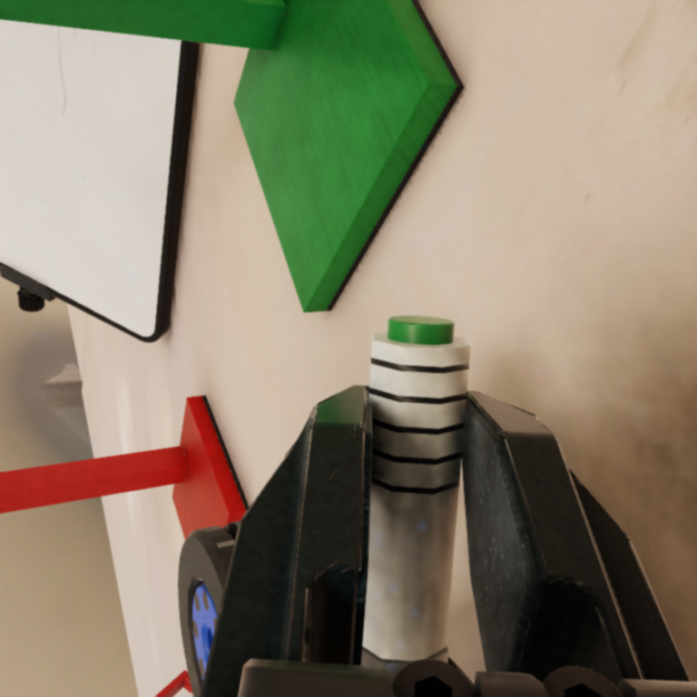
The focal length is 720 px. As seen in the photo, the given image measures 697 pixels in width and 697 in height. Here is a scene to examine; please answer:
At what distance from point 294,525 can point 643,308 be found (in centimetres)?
7.4

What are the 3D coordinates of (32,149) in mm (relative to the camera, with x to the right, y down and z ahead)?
(-173, -109, 392)

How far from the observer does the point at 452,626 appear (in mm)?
185

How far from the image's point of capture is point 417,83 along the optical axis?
161 mm

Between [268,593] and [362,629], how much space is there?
12mm

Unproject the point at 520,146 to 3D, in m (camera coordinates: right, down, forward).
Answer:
(0.036, -0.042, 0.148)

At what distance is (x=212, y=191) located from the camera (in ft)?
1.091

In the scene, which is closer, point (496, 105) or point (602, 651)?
point (602, 651)

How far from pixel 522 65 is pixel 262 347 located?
171 mm

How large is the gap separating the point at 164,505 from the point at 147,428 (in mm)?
60

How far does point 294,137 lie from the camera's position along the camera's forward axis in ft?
0.728

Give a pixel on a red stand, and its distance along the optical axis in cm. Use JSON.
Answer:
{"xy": [193, 467], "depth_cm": 36.4}

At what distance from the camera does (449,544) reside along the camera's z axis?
0.121 m

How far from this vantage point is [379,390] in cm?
11.7

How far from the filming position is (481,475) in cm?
10.5

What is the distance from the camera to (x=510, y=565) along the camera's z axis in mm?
86

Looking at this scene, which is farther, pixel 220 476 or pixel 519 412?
pixel 220 476

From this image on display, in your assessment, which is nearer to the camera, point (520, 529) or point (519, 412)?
point (520, 529)
